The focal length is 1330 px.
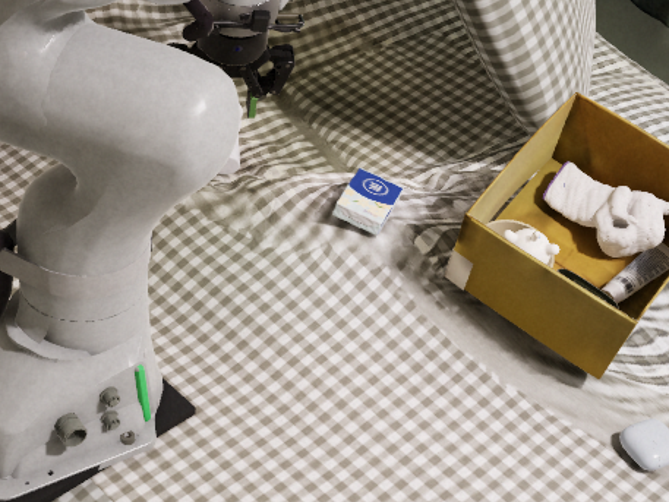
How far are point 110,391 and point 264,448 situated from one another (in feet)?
0.513

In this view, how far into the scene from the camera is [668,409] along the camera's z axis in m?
1.308

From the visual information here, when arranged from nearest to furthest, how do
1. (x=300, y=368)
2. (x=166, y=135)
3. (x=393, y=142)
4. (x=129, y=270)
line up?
1. (x=166, y=135)
2. (x=129, y=270)
3. (x=300, y=368)
4. (x=393, y=142)

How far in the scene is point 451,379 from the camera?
4.223 ft

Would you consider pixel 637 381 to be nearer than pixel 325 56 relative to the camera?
Yes

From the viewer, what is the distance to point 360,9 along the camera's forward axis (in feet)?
5.915

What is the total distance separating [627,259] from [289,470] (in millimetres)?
432

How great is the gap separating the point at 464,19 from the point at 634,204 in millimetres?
269

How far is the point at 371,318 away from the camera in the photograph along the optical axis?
1324mm

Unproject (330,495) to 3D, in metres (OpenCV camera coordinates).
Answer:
(-0.004, 0.217, 1.184)

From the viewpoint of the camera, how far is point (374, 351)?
130.1 cm

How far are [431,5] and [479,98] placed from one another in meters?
0.215

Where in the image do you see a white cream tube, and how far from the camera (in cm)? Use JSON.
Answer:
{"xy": [663, 261], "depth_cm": 138.2}

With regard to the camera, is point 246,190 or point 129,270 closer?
point 129,270

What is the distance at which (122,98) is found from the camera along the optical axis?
3.172 ft

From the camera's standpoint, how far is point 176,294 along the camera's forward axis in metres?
1.351

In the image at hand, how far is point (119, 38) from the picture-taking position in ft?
3.269

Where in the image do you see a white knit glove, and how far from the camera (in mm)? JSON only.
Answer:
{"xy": [622, 215], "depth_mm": 1345}

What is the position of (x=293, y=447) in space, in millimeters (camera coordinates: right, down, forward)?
(-38, 180, 1223)

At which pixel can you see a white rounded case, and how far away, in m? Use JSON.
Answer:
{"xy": [655, 451], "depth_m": 1.229}
